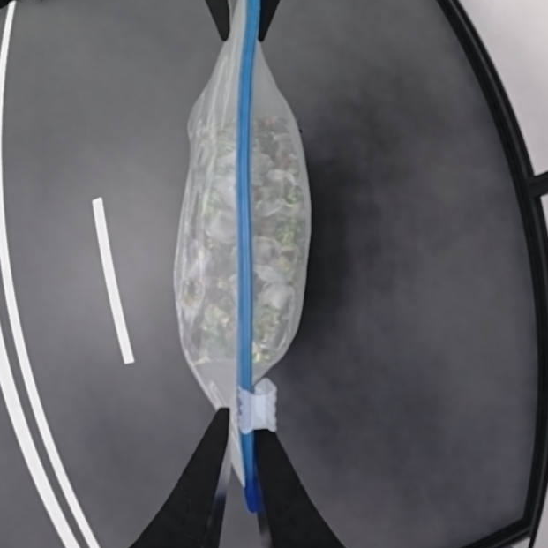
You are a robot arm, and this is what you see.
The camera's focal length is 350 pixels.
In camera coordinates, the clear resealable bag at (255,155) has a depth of 12 centimeters.
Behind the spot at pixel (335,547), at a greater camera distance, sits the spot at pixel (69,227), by 22 centimeters.
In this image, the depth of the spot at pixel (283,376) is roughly 29 centimeters.
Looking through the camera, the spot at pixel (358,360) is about 29 centimeters away.
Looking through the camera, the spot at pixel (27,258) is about 28 centimeters away.
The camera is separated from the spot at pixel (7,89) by 28 centimeters.
